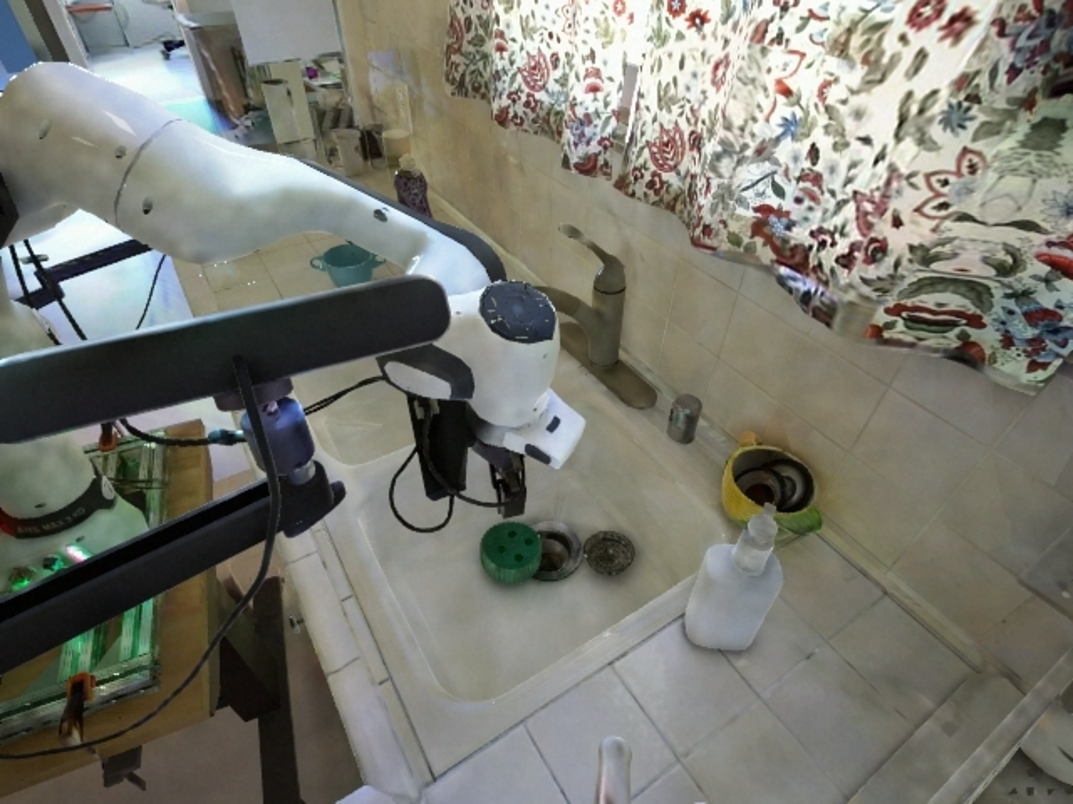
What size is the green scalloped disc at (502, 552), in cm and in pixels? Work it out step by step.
Actual size ≈ 9.9 cm
Edges: (479, 552), (541, 552)
Size in pixels = 541 - 479 = 62 px
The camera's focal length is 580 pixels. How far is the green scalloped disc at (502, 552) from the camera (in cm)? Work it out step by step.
Distance = focal length × actual size / size in pixels = 580 × 9.9 / 62 = 92.6 cm
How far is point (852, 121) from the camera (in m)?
0.502
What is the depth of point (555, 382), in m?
1.003
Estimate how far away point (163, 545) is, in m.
0.276
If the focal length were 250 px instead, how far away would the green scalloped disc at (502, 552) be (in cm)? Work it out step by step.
Distance = focal length × actual size / size in pixels = 250 × 9.9 / 62 = 39.9 cm
